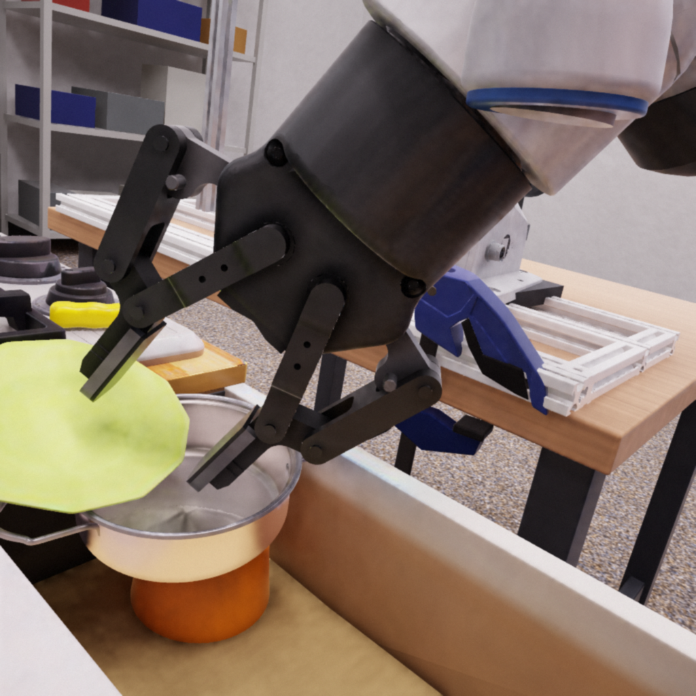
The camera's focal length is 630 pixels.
- Tell me the distance between the camera and the stove knob located at 32,262.
[a] 39 cm
[b] 85 cm
[c] 183 cm
[d] 397 cm
- [a] 39 cm
- Tell me the distance between the camera and the spot at pixel 98,637.
[a] 27 cm
[b] 18 cm
- [a] 27 cm
- Tell me the distance between the camera and the spot at pixel 664,109.
[a] 49 cm
[b] 26 cm
- [b] 26 cm
- Tell me the distance between the camera and the spot at pixel 20,266.
[a] 39 cm
[b] 11 cm
[c] 21 cm
[d] 6 cm
- [a] 39 cm
